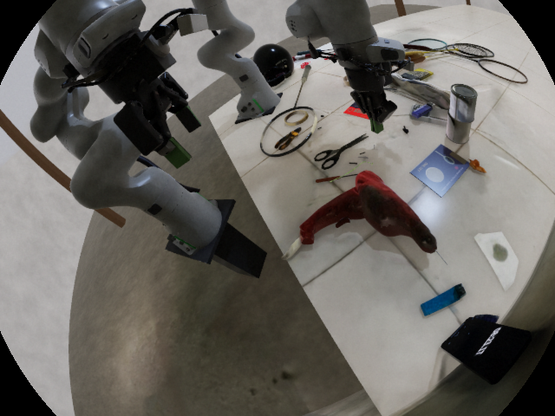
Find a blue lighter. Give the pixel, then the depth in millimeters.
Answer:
[444,300], 233 millimeters

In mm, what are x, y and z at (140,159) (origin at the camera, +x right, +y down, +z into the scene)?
(-383, -134, 486)

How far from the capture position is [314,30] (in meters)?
0.269

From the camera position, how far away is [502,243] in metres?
0.215

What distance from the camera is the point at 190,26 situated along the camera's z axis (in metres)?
0.126

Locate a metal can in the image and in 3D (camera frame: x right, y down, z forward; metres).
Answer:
(465, 106), at (0.391, -0.212, 0.272)

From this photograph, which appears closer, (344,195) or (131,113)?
(131,113)

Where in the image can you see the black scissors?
(337, 155)

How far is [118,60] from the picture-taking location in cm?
13.4

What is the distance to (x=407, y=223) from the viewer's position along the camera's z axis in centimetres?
29.6

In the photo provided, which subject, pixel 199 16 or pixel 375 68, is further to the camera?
pixel 375 68

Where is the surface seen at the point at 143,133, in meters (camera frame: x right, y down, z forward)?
(-0.135, -0.074, 0.171)

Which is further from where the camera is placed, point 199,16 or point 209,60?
point 209,60

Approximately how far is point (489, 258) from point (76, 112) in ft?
3.355

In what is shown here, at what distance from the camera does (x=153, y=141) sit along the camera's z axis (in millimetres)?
179

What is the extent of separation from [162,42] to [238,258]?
659 millimetres

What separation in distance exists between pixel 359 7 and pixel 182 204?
54.2 cm

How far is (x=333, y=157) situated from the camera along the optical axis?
50.8 centimetres

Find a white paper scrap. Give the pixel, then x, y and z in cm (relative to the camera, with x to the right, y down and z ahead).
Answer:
(498, 248), at (39.4, 7.2, 21.8)

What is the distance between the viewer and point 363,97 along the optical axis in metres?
0.371

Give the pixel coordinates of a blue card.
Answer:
(451,168)

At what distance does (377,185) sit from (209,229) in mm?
423
